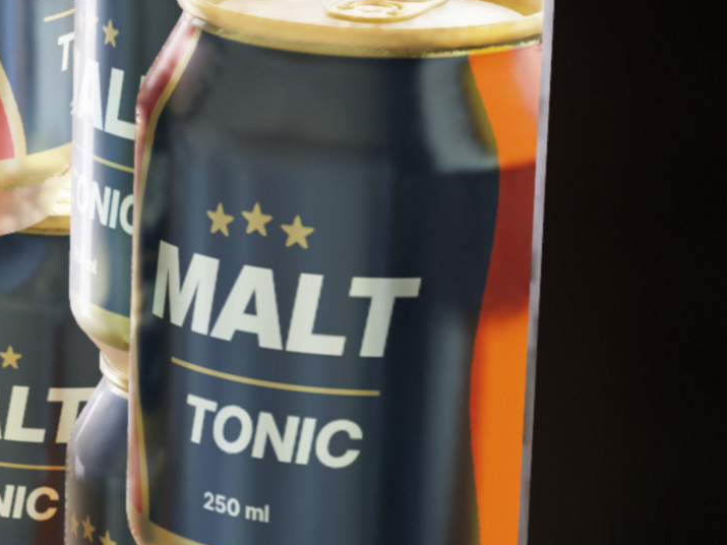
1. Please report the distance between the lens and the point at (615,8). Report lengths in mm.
430 millimeters
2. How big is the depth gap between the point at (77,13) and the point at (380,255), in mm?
130 millimeters
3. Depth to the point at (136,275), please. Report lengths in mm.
578 millimeters
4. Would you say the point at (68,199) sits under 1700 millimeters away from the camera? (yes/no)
Yes
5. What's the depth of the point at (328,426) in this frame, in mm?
558 millimeters
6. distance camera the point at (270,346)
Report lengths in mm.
558 millimeters
